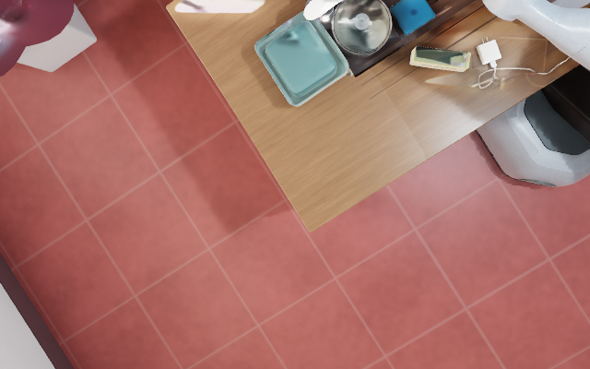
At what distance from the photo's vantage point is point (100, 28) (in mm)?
2304

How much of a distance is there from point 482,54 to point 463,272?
1.069m

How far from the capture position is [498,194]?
2.208 metres

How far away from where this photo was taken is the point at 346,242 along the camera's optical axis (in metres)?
2.268

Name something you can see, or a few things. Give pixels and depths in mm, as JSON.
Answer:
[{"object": "white charger adapter", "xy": [488, 55], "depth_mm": 1477}, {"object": "small blue box", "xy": [417, 12], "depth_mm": 1508}, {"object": "tissue box", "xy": [454, 59], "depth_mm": 1439}]

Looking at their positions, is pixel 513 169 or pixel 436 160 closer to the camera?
pixel 513 169

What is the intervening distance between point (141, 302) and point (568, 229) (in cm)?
184.6

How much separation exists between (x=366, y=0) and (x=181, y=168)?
46.58 inches

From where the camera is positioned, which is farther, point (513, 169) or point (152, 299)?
point (152, 299)

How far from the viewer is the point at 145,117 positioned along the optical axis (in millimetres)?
2309

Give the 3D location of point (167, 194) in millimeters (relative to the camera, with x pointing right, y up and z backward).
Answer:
(-557, -42, -2319)

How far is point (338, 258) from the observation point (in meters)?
2.274

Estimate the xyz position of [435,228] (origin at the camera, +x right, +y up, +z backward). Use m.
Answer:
(0.591, -0.184, -2.236)

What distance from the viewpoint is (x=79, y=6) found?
2.307 m

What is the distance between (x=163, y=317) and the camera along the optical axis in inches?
92.49

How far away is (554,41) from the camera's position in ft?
3.200

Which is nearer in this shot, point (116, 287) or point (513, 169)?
point (513, 169)

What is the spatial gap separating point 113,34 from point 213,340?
4.601 ft
